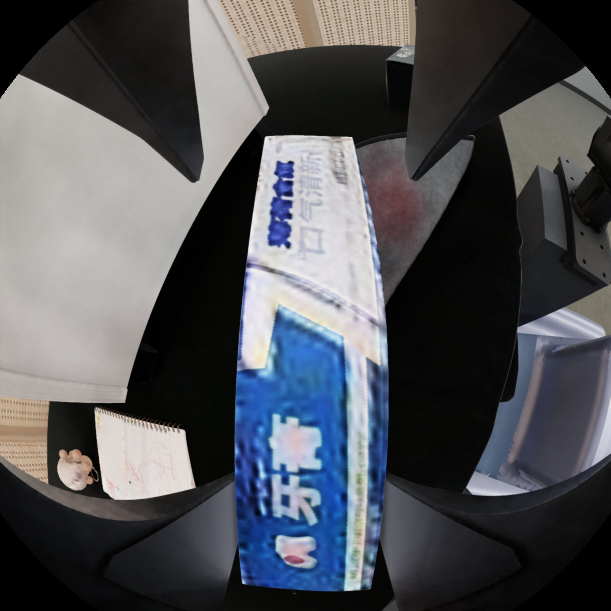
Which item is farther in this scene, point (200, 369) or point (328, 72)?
point (328, 72)

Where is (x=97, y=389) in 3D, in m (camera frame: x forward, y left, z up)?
(0.161, 0.182, -0.073)

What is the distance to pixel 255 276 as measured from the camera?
0.10 metres

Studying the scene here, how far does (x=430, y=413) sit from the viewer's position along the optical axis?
18.9 centimetres

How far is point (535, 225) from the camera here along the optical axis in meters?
0.22

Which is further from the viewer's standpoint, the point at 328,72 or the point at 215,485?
the point at 328,72

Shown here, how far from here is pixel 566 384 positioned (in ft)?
0.64

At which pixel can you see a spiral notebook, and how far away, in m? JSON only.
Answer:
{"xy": [121, 463], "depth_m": 0.244}

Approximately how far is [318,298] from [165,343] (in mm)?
256

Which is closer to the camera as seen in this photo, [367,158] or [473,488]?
[367,158]

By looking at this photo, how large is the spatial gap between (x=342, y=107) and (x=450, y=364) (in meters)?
0.40

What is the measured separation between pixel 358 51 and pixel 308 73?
0.564 feet

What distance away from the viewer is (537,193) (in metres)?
0.22

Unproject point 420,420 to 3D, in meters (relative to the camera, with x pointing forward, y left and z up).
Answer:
(0.190, -0.100, -0.100)

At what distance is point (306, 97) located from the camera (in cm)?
35.0

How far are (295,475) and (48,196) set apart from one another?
0.21 metres

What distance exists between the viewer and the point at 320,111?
32.8 centimetres

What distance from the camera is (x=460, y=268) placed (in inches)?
8.47
